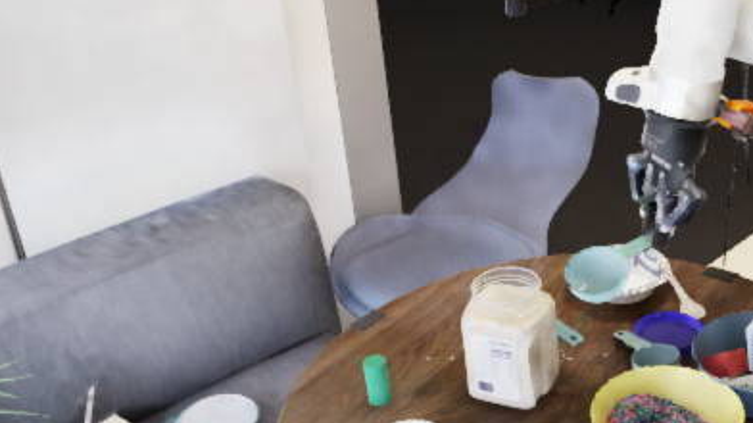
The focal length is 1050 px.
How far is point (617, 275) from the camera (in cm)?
132.1
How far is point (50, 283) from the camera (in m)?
2.33
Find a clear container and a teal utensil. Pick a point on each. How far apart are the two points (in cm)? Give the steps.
Clear container: at (494, 354), depth ≈ 129.7 cm
Teal utensil: at (606, 264), depth ≈ 133.2 cm
Difference in the image plane ≈ 17.9 cm
Depth difference = 133.2 - 129.7 = 3.5 cm
Straight-line distance = √(difference in the image plane² + depth difference²) = √(17.9² + 3.5²) = 18.2 cm
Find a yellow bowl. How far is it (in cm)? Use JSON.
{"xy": [715, 398], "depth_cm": 124.8}
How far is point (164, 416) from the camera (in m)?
2.43
